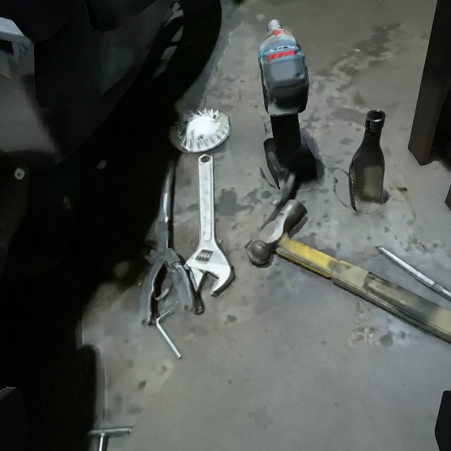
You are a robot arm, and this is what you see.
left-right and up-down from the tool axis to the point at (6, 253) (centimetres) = 24.1 left / 12.3 down
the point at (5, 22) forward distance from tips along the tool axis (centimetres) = 35.6
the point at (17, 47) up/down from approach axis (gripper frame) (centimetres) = 7.9 up
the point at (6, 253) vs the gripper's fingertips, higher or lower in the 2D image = higher
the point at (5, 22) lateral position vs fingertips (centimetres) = 21.3 left
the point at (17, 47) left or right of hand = left
